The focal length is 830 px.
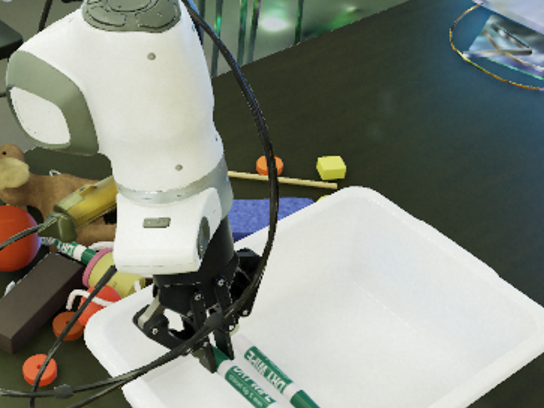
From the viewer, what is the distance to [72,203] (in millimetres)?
692

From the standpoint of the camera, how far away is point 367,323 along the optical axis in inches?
35.75

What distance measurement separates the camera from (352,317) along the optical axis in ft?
2.994

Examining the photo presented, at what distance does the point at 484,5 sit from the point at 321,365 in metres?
0.873

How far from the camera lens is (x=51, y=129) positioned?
620 mm

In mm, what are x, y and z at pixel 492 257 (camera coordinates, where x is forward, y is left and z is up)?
(1016, -255, -64)

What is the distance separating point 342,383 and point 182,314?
0.215 meters

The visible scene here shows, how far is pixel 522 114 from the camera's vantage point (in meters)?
1.261

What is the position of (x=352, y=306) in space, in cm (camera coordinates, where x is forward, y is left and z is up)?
(92.5, -8.8, -11.3)

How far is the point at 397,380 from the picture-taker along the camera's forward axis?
2.792 feet

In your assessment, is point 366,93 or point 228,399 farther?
point 366,93

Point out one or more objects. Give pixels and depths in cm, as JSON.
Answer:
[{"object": "dark block", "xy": [41, 302], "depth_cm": 85.1}]

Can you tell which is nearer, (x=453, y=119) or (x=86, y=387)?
(x=86, y=387)

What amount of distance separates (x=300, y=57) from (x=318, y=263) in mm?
510

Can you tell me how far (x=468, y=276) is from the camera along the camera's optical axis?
2.771ft

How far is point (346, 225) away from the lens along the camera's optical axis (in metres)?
0.930

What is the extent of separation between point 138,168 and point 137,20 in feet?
0.356
